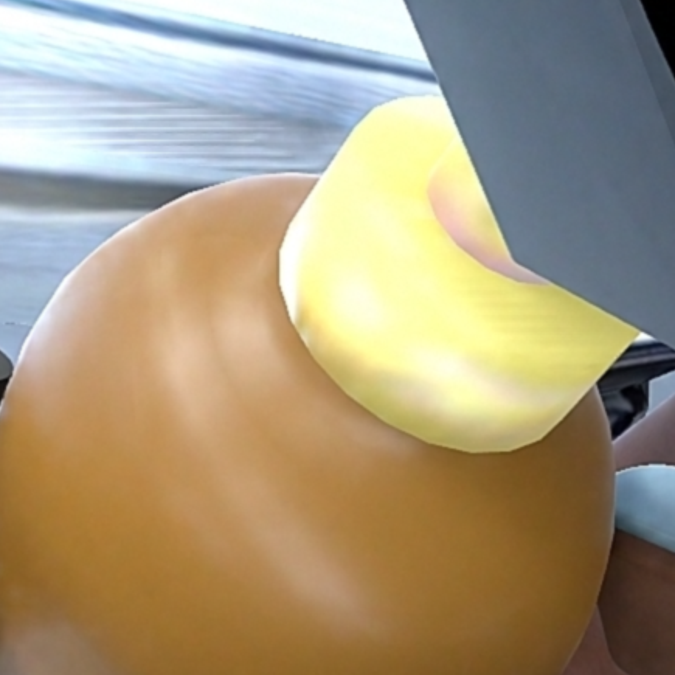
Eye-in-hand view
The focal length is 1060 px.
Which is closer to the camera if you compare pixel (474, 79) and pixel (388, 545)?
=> Pixel (474, 79).
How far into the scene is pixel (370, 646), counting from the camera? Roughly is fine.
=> 4 in.
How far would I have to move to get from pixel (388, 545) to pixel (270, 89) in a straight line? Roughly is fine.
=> 6 in.
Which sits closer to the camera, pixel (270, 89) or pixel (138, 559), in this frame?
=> Pixel (138, 559).
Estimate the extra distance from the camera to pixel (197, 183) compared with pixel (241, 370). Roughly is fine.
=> 5 in.
